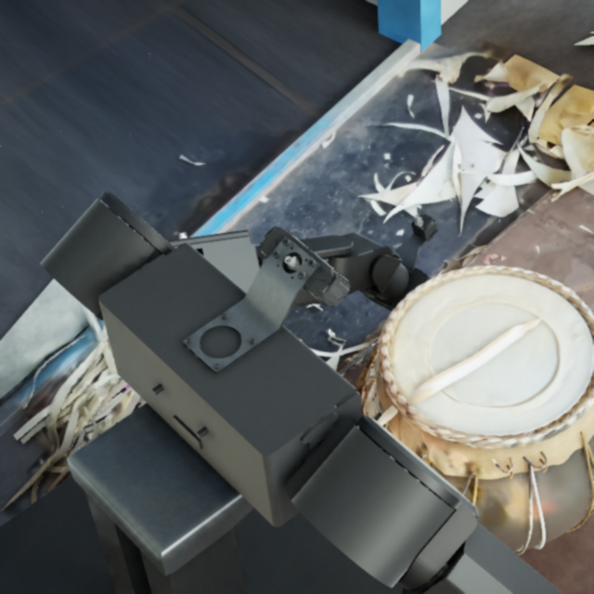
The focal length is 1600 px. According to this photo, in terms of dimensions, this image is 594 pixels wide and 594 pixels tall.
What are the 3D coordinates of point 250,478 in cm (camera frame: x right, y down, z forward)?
(-4.3, 16.8, 147.9)

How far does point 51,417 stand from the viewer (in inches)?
91.92

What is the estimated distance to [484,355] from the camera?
194.7 centimetres

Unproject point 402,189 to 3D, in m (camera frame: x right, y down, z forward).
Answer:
(0.172, -0.175, 2.607)

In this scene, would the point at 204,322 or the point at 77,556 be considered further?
the point at 77,556

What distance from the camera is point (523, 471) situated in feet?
6.23

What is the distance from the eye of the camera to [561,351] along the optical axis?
1948mm

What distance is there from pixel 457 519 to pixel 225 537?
263 millimetres

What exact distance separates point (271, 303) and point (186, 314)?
0.09 m

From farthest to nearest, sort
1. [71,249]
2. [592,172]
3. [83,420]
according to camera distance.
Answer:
[592,172] → [83,420] → [71,249]

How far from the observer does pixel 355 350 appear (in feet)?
7.86

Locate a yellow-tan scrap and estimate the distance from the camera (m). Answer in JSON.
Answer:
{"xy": [583, 101], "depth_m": 2.718}

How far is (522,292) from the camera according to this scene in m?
2.01

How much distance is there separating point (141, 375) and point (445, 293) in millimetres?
569

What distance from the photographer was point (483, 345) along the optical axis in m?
1.97

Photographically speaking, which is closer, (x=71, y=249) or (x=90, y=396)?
(x=71, y=249)

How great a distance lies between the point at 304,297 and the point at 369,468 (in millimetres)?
731

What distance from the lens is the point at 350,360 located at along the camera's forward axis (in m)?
2.39
